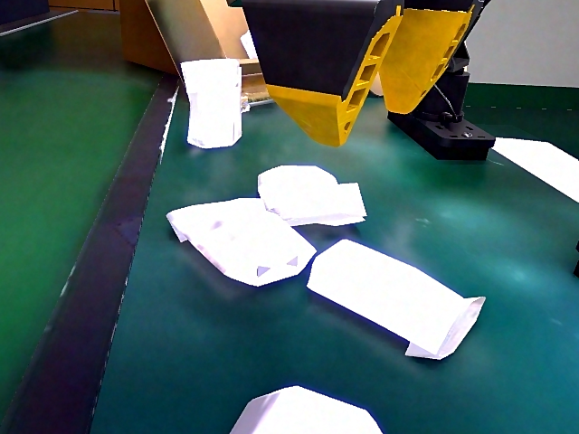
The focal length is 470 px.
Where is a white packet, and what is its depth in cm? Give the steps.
Position in the image: (383, 284)
Edge pixels: (312, 270), (465, 334)
Apparent size = sqrt((465 - 312)^2 + (334 - 270)^2) = 166 px
Actual size ≈ 9.7 cm
Depth = focal length * actual size / apparent size = 470 * 9.7 / 166 = 27.5 cm
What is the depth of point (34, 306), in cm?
27.4
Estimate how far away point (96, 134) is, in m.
0.555
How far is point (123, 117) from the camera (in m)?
0.625
